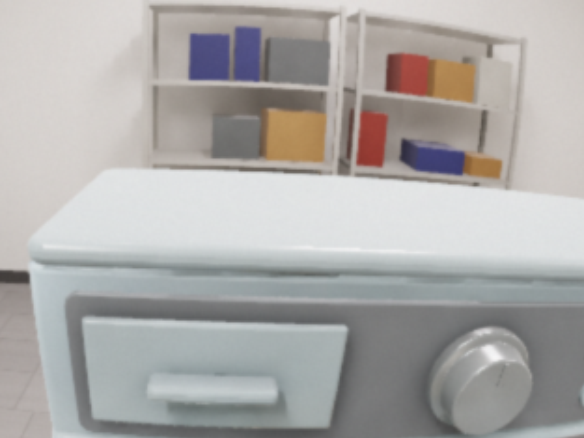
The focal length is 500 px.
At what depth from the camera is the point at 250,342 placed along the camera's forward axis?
0.180 m

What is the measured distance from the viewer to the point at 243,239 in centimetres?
18.3

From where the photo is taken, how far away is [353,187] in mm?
288

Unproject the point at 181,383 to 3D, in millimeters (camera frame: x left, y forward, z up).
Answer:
(40, 174, -61)

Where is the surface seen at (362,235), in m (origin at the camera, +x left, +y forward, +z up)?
(-0.029, 0.200, -0.006)

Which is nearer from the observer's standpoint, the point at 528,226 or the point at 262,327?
the point at 262,327

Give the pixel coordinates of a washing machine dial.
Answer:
(497, 384)

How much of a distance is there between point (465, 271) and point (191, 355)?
0.365ft

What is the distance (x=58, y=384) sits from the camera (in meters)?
0.184

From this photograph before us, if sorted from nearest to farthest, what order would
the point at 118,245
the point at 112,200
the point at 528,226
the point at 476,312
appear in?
the point at 118,245 < the point at 476,312 < the point at 112,200 < the point at 528,226

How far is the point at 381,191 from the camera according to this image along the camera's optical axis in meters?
0.285

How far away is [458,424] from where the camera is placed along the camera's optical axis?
0.188 m

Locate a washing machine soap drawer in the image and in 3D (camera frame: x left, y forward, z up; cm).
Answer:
[209, 362], at (3.0, 18.1, -5.4)

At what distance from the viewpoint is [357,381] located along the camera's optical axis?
0.646ft

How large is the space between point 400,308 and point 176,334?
0.086 m

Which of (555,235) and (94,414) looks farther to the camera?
(555,235)

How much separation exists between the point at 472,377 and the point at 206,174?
0.613 ft

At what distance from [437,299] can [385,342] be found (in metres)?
0.027

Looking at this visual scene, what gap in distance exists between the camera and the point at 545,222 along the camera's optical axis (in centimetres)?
25.7
